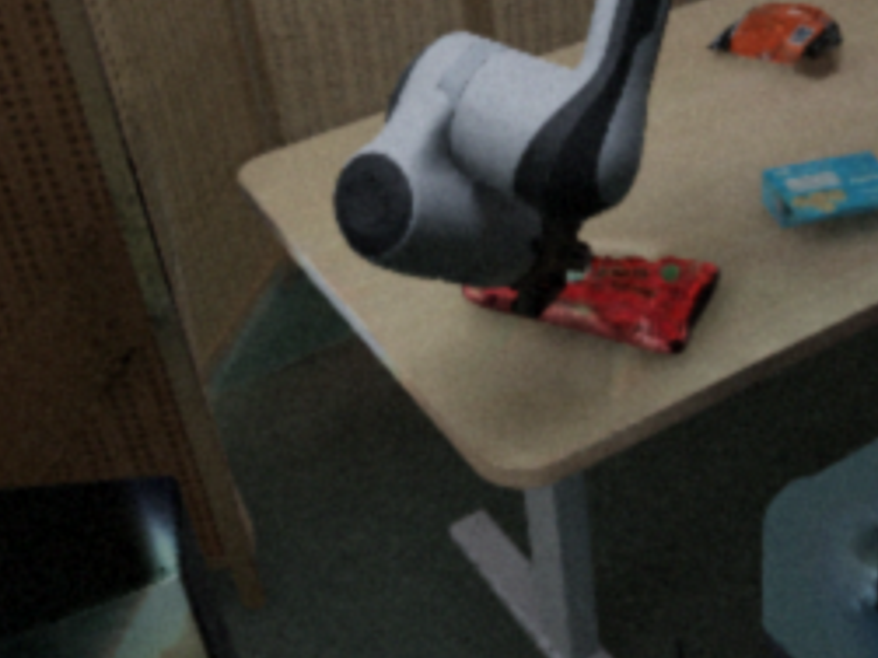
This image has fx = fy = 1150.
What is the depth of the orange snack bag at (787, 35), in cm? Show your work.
Actual size: about 16.1 cm
Edges: (717, 35), (843, 35)
Size in pixels = 843 - 717 = 126 px
Depth = focal length * actual size / size in pixels = 1150 * 16.1 / 126 = 146.9 cm
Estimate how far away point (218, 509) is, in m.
1.711
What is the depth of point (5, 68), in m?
1.349
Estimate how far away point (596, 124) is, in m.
0.739
